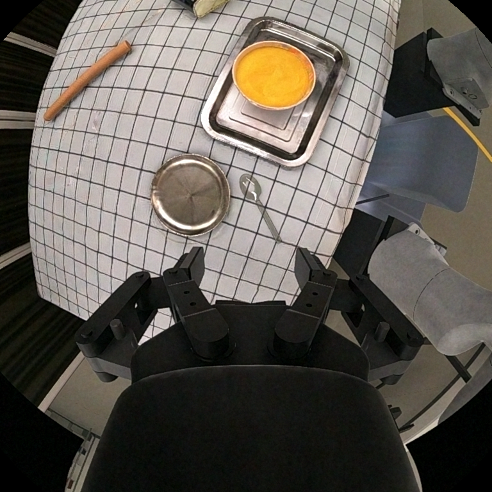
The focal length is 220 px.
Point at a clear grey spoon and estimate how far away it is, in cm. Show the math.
Pixel: (272, 229)
Endpoints: (243, 174), (278, 243)
Apparent size = √((278 - 243)² + (243 - 174)²) = 77 px
Real size ≈ 13.3 cm
Distance from the camera = focal length · real size / apparent size = 220 · 13.3 / 77 = 38.0 cm
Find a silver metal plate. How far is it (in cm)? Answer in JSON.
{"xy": [194, 182], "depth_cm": 34.6}
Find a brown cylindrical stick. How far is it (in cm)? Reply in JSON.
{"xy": [117, 50], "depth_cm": 23.4}
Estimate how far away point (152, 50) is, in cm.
25.7
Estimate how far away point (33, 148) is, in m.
0.306
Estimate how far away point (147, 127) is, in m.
0.313
